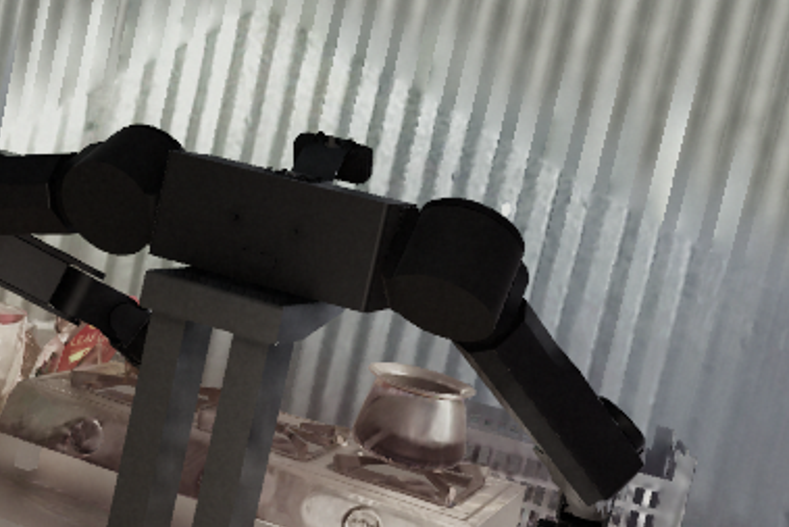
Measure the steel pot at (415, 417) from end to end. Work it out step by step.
Physical size ~ 16.0 cm
Edges: (362, 404), (465, 430)
Apparent size = sqrt((465 - 362)**2 + (430 - 404)**2) = 106 px
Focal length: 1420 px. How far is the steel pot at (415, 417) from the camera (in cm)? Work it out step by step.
Depth = focal length * physical size / apparent size = 1420 * 16.0 / 106 = 214.3 cm
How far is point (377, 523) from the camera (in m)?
1.995
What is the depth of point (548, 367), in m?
1.557
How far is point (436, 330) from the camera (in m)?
1.516
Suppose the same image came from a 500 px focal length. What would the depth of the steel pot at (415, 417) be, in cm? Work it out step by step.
Depth = focal length * physical size / apparent size = 500 * 16.0 / 106 = 75.5 cm
